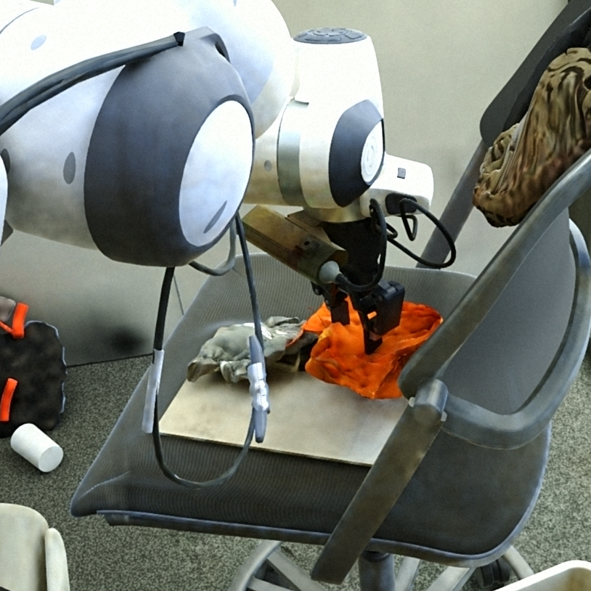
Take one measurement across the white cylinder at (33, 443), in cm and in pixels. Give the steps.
True size ≈ 12.8 cm
Edges: (15, 430), (58, 463)
Size in the image = √((58 − 15)² + (463 − 430)²) = 54 px
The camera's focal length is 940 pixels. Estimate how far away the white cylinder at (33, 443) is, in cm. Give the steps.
Distance from the camera = focal length × true size ÷ size in the image = 940 × 12.8 ÷ 54 = 222.8 cm
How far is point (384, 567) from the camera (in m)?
1.31
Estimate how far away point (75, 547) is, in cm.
195.3
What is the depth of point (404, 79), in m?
2.09
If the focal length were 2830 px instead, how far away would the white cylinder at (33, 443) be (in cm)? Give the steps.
Distance from the camera = focal length × true size ÷ size in the image = 2830 × 12.8 ÷ 54 = 670.8 cm
